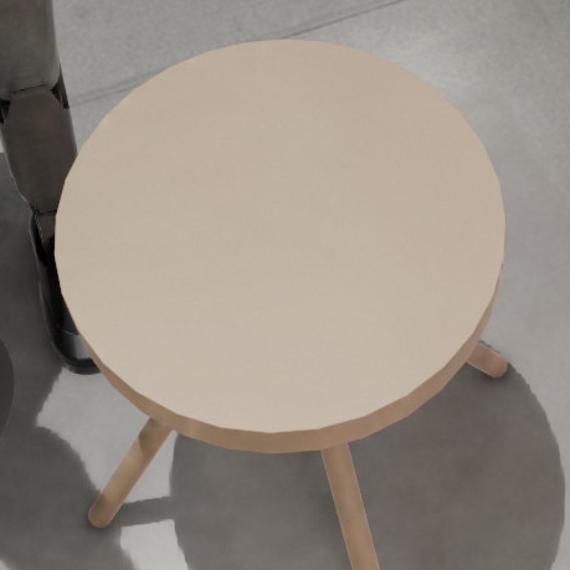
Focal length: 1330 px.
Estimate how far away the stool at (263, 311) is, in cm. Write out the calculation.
Real size: about 31.2 cm
Endpoints: (54, 231), (447, 382)
Apparent size = sqrt((447 - 54)^2 + (382 - 231)^2) = 421 px
Depth = focal length * real size / apparent size = 1330 * 31.2 / 421 = 98.6 cm
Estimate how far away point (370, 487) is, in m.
1.351
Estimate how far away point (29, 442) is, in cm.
140.0
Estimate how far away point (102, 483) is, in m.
1.370
